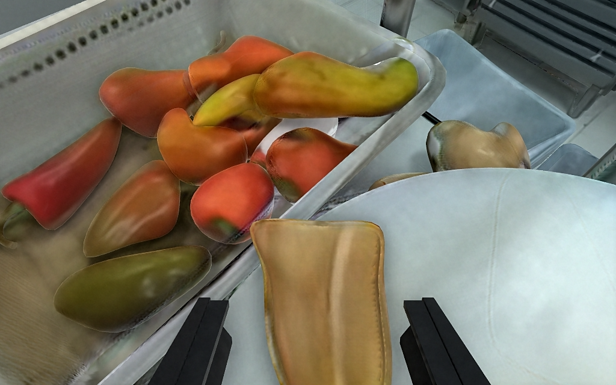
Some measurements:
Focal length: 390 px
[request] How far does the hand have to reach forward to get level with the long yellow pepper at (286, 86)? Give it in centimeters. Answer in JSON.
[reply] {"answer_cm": 16.2}
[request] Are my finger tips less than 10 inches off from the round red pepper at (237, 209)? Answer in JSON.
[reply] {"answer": true}
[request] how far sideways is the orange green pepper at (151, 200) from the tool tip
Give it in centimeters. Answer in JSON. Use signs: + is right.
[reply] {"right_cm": -13.0}
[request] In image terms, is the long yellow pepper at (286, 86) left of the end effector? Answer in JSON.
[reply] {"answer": true}
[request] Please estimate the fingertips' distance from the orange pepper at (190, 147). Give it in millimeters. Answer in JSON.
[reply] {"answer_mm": 191}
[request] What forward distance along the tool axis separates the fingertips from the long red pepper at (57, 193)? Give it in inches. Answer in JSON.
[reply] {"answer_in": 6.0}
